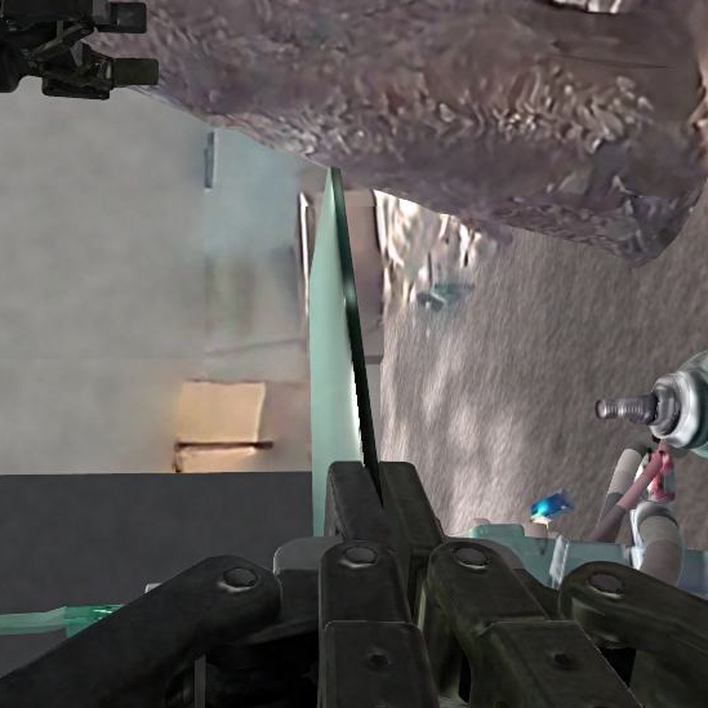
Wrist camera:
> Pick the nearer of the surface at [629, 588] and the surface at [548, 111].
surface at [629, 588]
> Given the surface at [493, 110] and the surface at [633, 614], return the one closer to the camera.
surface at [633, 614]
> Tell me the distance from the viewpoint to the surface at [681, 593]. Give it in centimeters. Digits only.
12.2
